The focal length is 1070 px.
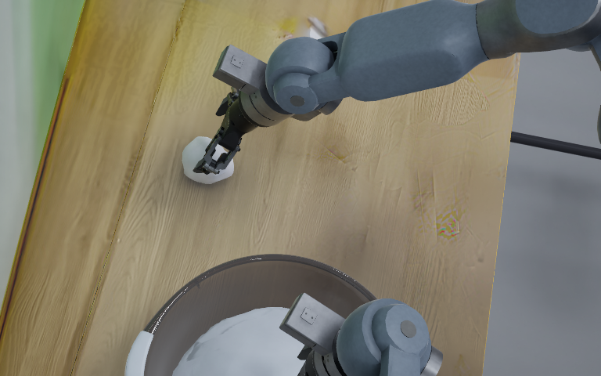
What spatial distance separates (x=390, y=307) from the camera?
1.088m

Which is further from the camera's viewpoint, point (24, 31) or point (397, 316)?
point (24, 31)

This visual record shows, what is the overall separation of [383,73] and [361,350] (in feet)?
1.258

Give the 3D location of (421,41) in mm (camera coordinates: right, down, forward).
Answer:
(145, -174, 1276)

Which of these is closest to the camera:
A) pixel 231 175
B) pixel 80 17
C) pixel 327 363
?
pixel 327 363

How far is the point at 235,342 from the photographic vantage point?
1.486m

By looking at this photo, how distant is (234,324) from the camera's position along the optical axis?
153.4 centimetres

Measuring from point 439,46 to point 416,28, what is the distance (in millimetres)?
44

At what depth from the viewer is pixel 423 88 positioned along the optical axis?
1.318 meters

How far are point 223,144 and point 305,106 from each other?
0.197 metres

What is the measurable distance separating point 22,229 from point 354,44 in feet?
2.109

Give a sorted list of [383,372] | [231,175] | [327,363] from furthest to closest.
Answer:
[231,175] > [327,363] > [383,372]

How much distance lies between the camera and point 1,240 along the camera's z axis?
153.8 cm

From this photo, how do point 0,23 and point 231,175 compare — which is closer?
point 0,23

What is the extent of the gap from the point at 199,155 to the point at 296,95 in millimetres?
352

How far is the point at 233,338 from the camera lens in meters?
1.499

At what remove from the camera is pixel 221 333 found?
1.522 metres

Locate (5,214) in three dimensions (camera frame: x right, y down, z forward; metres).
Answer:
(-0.426, 0.038, 1.540)

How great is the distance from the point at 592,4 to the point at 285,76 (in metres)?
0.390

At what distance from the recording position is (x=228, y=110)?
5.146ft

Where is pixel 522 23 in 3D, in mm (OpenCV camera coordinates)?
(252, -187, 1212)

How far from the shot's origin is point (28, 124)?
1603 millimetres

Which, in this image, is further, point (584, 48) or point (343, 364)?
point (584, 48)
